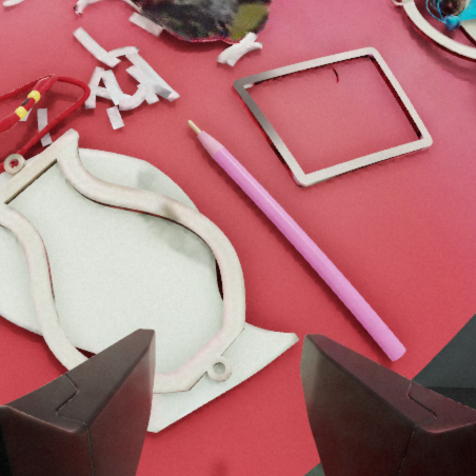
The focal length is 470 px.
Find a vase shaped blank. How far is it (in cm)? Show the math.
Location: (104, 294)
Opposite edges: (74, 346), (142, 213)
Span in the image = sqrt((142 - 74)**2 + (346 - 213)**2) = 149 px
Real span ~ 5.9 cm
Depth = focal length * real span / span in the image = 470 * 5.9 / 149 = 18.6 cm
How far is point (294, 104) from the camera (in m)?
0.203
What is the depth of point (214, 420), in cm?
17.5
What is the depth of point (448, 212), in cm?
19.4
